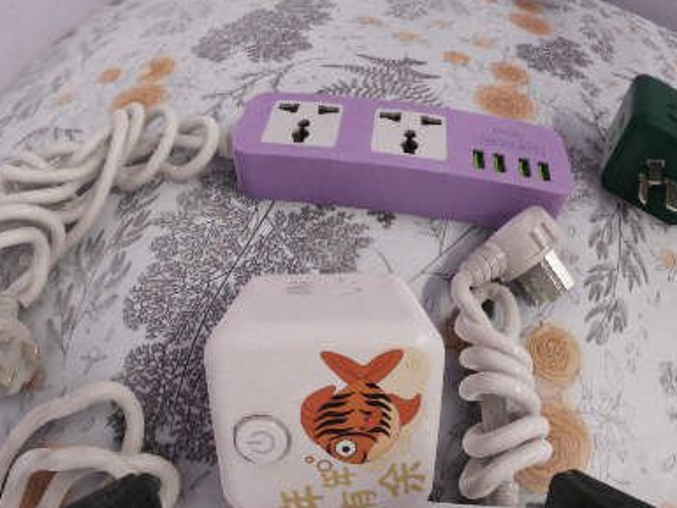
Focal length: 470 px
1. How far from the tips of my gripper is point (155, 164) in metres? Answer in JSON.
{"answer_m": 0.19}
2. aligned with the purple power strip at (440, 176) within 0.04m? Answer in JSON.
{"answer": false}
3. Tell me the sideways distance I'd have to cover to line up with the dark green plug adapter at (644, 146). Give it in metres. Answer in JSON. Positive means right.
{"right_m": 0.15}
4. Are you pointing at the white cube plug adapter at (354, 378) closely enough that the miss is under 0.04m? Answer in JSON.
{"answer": true}
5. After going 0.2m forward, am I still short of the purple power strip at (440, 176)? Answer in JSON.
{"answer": false}
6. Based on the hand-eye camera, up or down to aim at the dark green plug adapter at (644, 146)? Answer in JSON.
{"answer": "up"}
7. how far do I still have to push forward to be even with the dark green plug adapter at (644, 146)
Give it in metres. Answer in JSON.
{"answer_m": 0.14}
